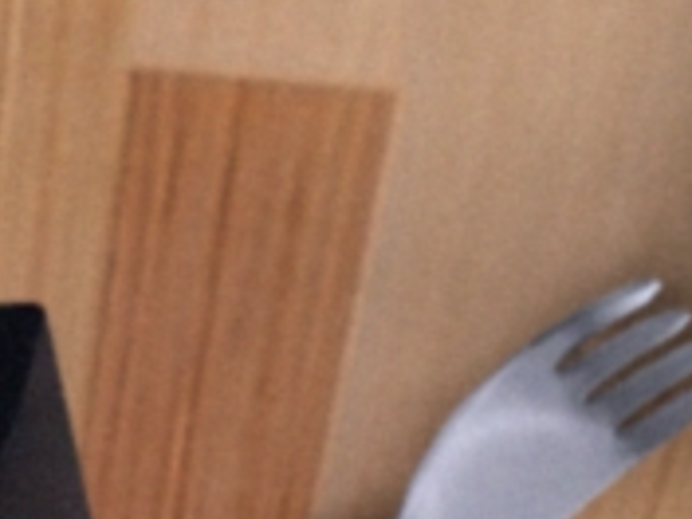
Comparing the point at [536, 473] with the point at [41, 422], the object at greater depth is the point at [536, 473].
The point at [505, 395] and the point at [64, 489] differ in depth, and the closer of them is the point at [64, 489].
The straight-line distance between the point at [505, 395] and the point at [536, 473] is 1.4 centimeters.
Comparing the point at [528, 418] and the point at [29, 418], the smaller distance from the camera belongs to the point at [29, 418].
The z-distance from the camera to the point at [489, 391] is 26.4 centimeters.
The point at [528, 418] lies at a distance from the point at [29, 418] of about 15.8 centimeters.
